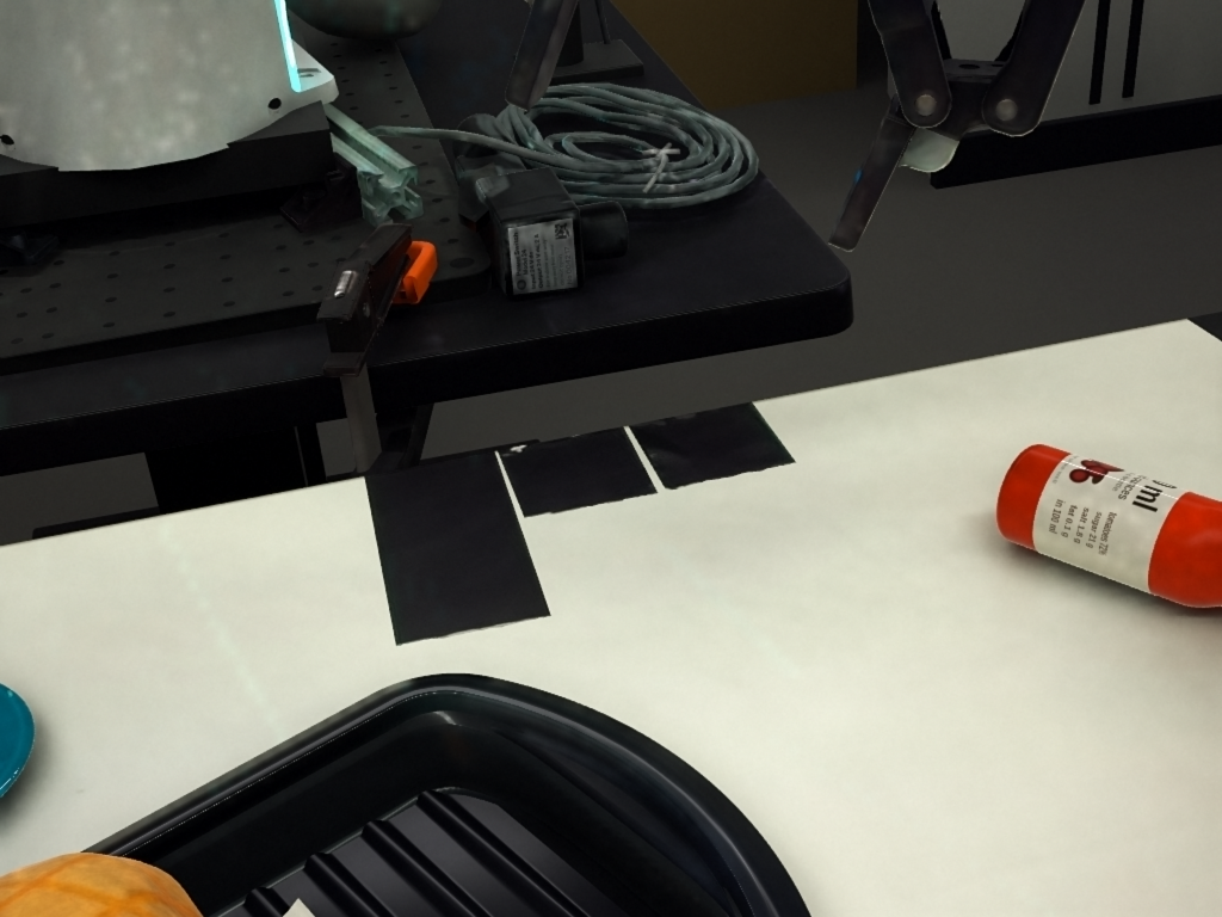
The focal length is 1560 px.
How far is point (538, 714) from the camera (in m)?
0.40
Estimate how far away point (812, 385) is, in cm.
220.4
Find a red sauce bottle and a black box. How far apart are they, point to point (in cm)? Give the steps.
Red sauce bottle: pixel (1072, 492), depth ~ 48.2 cm
Black box: pixel (503, 194), depth ~ 69.3 cm
Difference across the image ~ 23.0 cm
Depth difference = 69.3 - 48.2 = 21.1 cm
Total distance = sqrt(difference across the image**2 + depth difference**2) = sqrt(23.0**2 + 21.1**2) = 31.2 cm
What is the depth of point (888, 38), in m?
0.37
